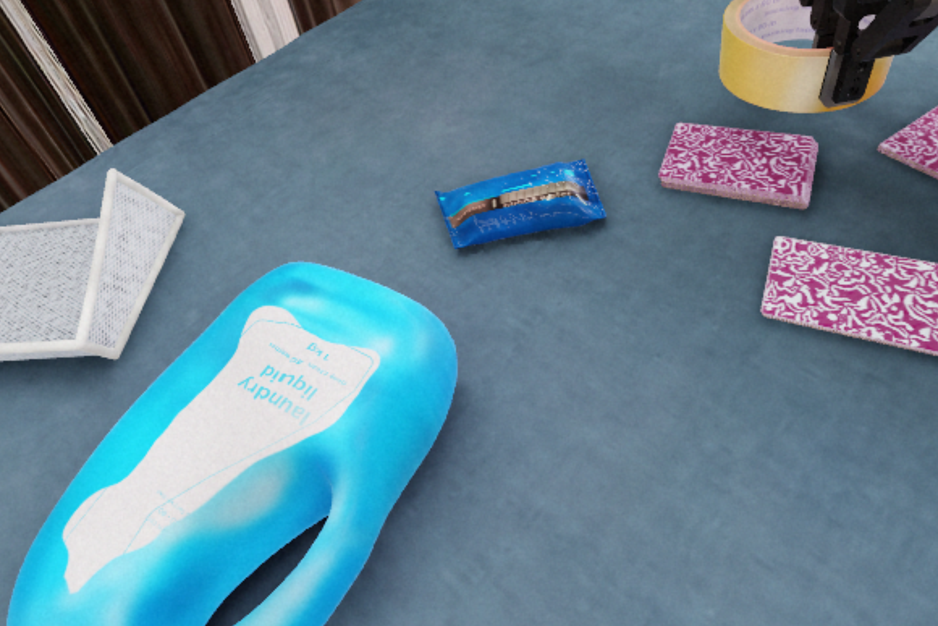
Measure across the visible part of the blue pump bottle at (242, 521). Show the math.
Actual span ≈ 13.5 cm
Edges: (111, 429), (345, 593)
Apparent span = √((345 − 111)² + (593 − 429)²) = 286 px
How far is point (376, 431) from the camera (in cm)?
28.4
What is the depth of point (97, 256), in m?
0.425
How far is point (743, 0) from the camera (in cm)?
42.7
